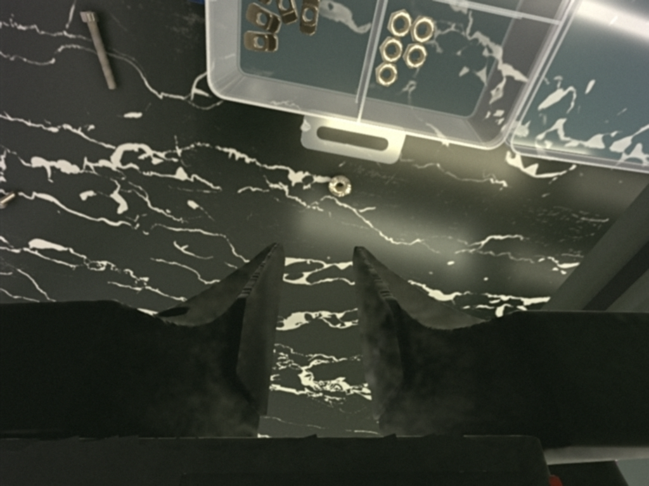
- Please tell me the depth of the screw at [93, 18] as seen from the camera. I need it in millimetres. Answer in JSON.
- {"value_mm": 162}
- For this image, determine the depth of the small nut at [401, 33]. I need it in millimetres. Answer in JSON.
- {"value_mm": 157}
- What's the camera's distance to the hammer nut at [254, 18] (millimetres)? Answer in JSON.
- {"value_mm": 156}
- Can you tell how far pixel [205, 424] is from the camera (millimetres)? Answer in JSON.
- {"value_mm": 62}
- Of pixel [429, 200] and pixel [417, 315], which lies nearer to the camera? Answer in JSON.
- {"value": "pixel [417, 315]"}
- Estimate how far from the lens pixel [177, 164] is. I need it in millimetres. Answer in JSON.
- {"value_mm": 209}
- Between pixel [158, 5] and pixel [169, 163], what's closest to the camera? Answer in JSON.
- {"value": "pixel [158, 5]"}
